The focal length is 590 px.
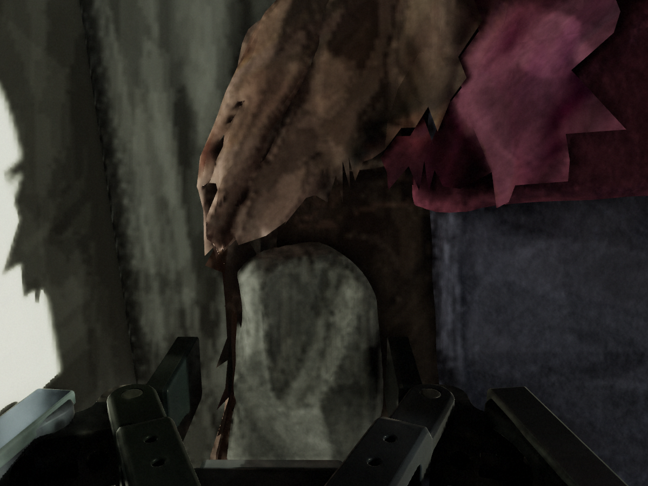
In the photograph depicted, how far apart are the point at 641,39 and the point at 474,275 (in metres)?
0.075

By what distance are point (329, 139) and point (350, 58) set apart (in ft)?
0.078

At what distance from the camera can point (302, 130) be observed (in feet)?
0.563

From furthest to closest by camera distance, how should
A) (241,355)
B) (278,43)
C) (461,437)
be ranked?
(241,355)
(278,43)
(461,437)

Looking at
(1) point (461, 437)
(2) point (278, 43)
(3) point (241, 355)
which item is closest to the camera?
(1) point (461, 437)

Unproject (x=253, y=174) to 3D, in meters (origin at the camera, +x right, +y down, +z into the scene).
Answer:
(-0.020, -0.019, 0.168)

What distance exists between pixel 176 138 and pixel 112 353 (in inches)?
3.41

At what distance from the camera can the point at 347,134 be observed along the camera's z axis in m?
0.171

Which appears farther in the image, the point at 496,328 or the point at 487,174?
the point at 496,328

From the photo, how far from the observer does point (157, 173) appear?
0.234 metres

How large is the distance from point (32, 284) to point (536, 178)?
0.472ft

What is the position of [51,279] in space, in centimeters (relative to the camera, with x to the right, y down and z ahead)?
(-8.6, 1.2, 18.8)

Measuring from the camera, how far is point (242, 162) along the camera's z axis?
16.6cm

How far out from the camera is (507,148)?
0.450ft

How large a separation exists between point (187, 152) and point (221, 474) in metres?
0.143

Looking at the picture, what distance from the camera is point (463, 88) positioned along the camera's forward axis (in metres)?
0.152

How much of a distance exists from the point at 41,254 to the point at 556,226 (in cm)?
15.5

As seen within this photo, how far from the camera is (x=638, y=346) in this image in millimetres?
177

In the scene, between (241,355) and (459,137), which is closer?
(459,137)

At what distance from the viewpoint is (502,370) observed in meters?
0.179

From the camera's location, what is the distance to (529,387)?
0.181 metres

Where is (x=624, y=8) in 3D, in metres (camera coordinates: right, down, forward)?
(0.064, -0.050, 0.126)

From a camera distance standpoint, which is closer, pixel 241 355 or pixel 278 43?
pixel 278 43
